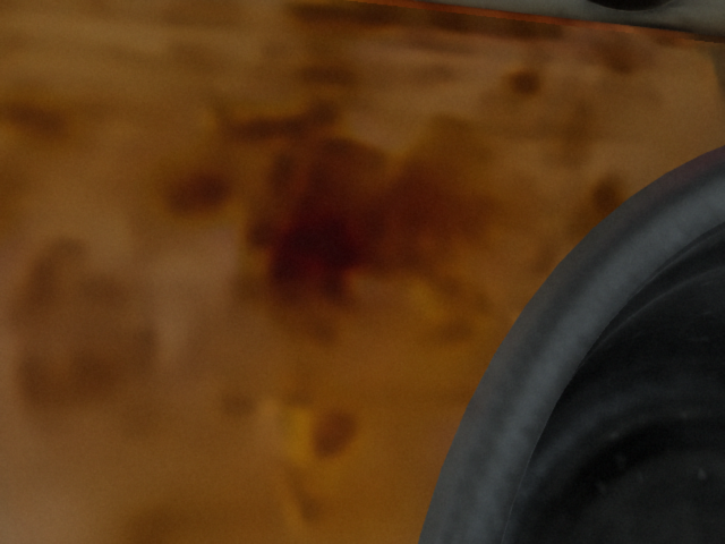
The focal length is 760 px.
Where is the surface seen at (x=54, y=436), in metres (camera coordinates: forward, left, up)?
(0.149, 0.060, -0.032)

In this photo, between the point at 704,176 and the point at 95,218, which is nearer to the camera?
the point at 704,176

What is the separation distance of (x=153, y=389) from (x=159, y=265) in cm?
2.6

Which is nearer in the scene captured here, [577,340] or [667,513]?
[577,340]

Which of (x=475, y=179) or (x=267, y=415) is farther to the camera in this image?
(x=475, y=179)

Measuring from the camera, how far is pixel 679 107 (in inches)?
8.18

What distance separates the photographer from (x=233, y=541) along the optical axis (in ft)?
0.498

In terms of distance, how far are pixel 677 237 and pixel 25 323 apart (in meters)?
0.122

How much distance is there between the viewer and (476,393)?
9.1 cm

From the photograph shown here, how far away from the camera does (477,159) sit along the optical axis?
0.188m

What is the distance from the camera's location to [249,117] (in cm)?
17.7

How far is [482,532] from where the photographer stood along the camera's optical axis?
86 mm

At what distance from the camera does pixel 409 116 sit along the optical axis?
0.187 metres

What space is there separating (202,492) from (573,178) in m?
0.116

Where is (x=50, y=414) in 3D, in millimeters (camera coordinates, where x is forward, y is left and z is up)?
(150, 61, -28)

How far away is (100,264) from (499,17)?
0.392 ft

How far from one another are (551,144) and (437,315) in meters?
0.056

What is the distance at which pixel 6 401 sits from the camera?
0.149m

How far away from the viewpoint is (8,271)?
15.5 cm

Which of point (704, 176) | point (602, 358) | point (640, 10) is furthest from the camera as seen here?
point (640, 10)

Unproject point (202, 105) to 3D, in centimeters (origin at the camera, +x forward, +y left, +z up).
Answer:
(17.5, 3.7, 3.8)

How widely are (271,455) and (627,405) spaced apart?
0.247 ft

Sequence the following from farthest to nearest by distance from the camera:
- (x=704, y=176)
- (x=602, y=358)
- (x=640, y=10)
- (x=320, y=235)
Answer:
(x=640, y=10), (x=320, y=235), (x=602, y=358), (x=704, y=176)
